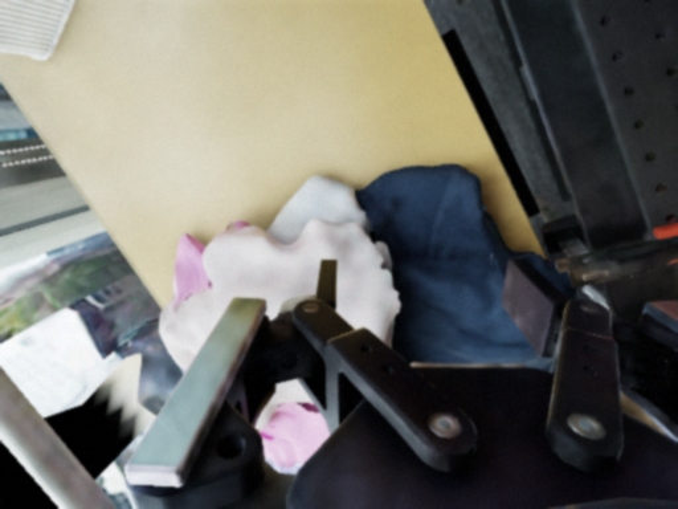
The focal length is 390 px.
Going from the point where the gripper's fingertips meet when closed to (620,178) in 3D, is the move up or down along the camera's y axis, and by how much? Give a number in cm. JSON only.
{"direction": "up", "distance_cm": 6.8}

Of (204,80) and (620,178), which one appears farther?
(204,80)

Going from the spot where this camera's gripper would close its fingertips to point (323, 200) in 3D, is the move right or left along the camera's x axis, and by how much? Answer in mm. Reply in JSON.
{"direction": "left", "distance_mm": 50}

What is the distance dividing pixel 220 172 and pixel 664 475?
422 mm

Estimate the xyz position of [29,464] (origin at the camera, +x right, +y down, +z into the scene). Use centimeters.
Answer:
(-33.0, 22.4, 41.4)

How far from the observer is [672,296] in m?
0.323

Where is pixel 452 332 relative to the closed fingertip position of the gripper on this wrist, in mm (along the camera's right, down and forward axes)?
(64, 59, 167)

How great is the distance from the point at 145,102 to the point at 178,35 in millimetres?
83

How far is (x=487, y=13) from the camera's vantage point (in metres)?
0.916

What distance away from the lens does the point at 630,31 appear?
0.260 m

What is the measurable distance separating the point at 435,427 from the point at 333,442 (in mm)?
21

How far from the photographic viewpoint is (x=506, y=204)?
1.142 ft

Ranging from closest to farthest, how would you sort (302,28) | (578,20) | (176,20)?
(578,20) < (302,28) < (176,20)

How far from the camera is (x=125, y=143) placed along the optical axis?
1.473ft

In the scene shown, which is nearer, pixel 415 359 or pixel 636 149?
pixel 636 149

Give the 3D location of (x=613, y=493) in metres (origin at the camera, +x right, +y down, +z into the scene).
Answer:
(0.047, 0.041, 0.066)

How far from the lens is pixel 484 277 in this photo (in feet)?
1.040

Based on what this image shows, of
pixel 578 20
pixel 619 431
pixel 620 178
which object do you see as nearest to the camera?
pixel 619 431

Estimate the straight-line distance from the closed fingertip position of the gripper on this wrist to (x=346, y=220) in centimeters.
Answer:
19.3

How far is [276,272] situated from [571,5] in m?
0.303

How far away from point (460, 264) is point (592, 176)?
122 mm

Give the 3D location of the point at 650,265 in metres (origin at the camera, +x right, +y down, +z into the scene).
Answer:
(0.226, 0.008, 0.281)

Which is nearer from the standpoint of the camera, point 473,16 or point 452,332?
point 452,332

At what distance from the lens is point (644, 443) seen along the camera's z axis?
0.076 metres

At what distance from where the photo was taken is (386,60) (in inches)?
13.20

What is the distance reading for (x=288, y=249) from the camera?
35.3 cm

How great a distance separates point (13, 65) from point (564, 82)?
583 mm
